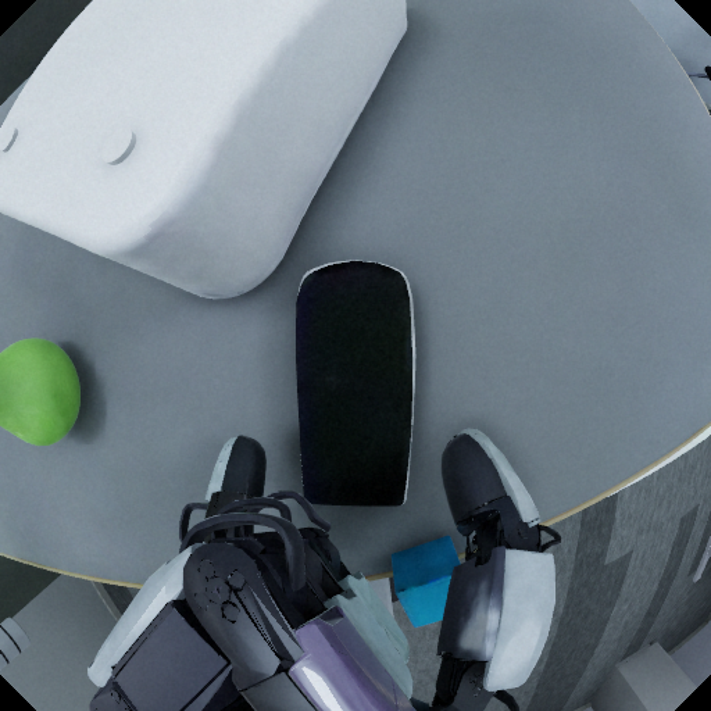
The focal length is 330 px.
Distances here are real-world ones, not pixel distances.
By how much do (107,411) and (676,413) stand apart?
1.432 feet

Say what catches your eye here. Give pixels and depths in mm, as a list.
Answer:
- green pear (32, 368): 129 mm
- blackboard eraser (370, 320): 144 mm

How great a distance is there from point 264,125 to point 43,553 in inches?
17.30

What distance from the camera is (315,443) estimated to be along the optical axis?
15.0cm

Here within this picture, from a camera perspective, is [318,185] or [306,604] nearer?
[306,604]

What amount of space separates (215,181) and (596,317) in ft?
0.718

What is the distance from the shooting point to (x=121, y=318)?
0.174 metres

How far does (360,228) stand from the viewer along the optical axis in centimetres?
16.9

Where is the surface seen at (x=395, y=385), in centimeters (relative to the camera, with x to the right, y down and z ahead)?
(1.8, 1.3, 14.6)

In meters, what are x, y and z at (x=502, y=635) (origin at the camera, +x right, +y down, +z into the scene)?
(0.043, 0.082, 0.065)

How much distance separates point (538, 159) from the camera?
164mm

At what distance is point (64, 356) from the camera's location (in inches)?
6.22

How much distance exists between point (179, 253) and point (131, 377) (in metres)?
0.120

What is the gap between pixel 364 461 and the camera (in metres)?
0.150

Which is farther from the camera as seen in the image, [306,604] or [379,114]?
[379,114]

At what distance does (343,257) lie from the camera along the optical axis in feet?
0.559

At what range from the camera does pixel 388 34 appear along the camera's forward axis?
135mm

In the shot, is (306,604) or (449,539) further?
(449,539)
